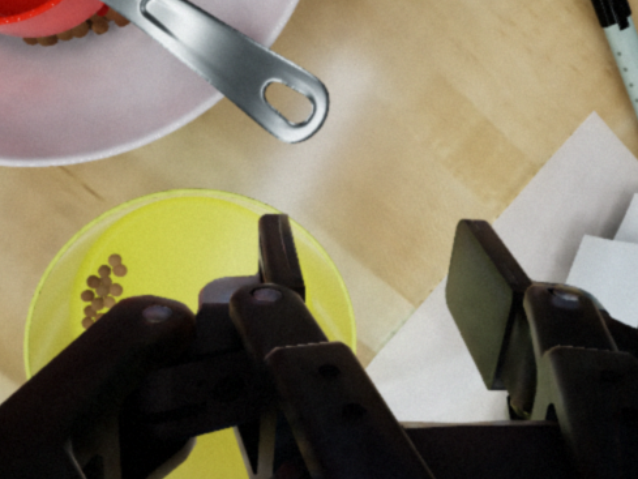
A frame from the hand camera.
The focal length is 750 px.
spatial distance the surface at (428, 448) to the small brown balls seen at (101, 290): 8.9 inches
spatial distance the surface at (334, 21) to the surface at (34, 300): 6.1 inches
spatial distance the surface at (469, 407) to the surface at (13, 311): 7.9 inches
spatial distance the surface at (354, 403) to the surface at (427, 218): 9.3 inches
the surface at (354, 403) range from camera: 3.6 inches
